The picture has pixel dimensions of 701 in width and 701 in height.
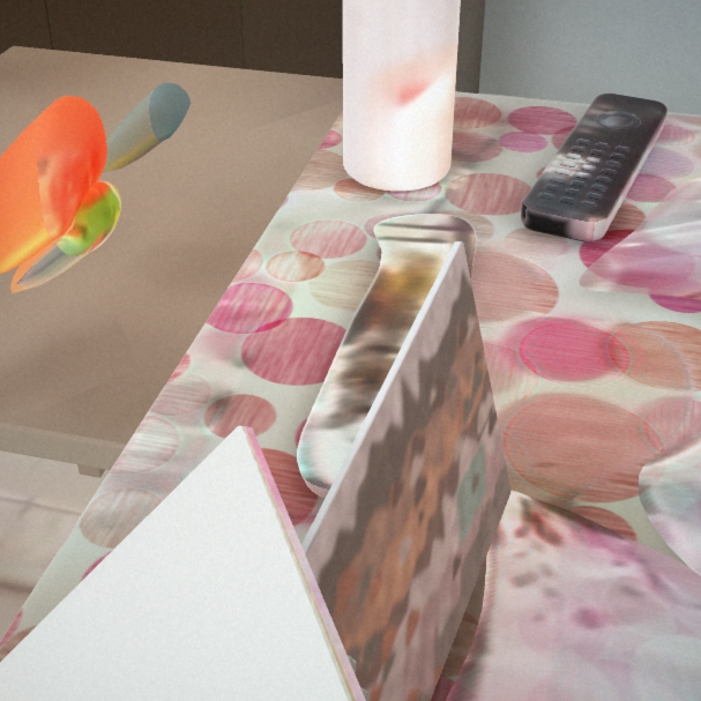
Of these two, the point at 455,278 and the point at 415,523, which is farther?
the point at 455,278

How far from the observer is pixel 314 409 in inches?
20.07

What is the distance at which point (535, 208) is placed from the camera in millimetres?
660

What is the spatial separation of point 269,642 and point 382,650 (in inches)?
3.75

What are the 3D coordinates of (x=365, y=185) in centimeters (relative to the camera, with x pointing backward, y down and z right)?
(-71.7, -10.7, 1.0)

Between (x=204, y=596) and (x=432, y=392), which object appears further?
(x=432, y=392)

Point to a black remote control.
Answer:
(587,159)

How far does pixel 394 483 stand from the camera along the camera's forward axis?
0.340m

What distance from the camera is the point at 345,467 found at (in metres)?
0.312

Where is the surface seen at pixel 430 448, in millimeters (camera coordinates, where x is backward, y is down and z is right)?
(-368, 33, 26)

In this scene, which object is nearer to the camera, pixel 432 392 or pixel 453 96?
pixel 432 392

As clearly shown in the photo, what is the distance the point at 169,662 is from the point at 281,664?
4.6cm

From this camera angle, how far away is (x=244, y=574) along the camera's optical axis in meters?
0.266

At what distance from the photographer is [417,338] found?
357 millimetres

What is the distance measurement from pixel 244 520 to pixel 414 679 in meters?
0.112

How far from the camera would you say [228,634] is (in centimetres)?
26.0

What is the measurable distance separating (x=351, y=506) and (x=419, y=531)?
5.5cm

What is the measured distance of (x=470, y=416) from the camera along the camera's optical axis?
406 mm

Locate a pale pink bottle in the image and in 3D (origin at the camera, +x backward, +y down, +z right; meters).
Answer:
(402, 126), at (-0.681, -0.138, 0.032)
